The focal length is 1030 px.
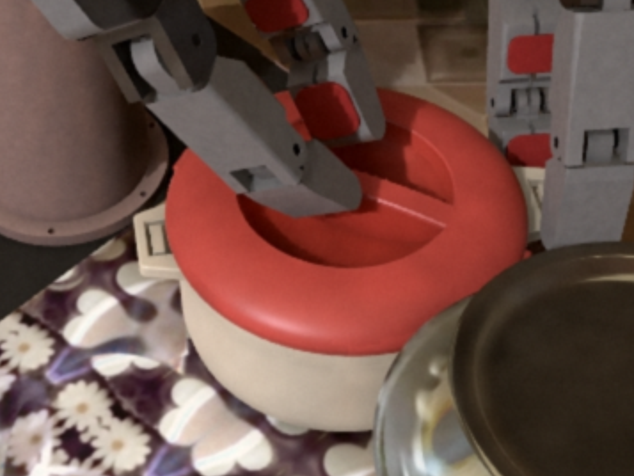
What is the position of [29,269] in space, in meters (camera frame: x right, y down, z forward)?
(-0.245, 0.027, 0.852)

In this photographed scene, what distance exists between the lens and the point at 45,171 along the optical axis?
82.5 centimetres

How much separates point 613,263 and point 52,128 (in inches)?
19.04

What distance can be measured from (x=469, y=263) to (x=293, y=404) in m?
0.117

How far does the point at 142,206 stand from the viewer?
2.930 feet

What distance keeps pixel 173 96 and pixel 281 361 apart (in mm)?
155

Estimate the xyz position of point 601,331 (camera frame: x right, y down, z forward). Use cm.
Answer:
(11.4, 3.8, 43.5)

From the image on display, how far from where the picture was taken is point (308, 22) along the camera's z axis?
0.500m

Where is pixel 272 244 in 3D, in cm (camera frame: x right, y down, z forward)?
(-2.3, 0.3, 53.2)

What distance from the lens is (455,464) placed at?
16.31 inches

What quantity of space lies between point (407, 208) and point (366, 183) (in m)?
0.025

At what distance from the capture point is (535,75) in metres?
0.593

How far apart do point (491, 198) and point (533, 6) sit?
0.394ft

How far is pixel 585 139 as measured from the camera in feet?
1.682

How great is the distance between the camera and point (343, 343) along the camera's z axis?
0.488m

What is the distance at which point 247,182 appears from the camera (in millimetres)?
483

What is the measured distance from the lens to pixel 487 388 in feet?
1.358
